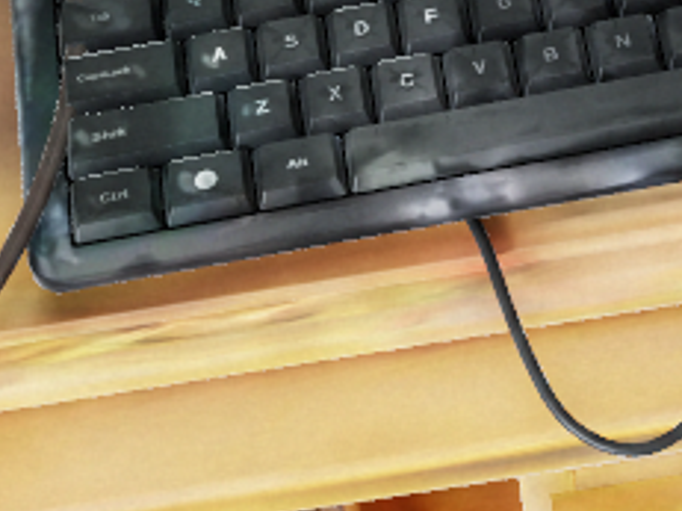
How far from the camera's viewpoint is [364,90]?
0.60m

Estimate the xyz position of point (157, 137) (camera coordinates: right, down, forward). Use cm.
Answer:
(-4.6, -3.0, 60.1)

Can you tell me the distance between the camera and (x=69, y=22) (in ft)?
2.04

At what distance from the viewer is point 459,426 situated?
0.62 m

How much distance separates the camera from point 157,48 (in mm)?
616

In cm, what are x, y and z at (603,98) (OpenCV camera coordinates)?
(6.6, -3.9, 59.1)

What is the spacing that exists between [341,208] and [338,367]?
0.06m

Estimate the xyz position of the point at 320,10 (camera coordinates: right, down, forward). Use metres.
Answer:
(-0.005, -0.064, 0.619)

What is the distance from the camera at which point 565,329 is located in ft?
2.06

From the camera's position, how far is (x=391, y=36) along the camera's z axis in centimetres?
60.9

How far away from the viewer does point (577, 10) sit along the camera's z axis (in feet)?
1.99

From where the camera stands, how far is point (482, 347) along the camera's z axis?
0.63 meters

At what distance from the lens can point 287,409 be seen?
629mm
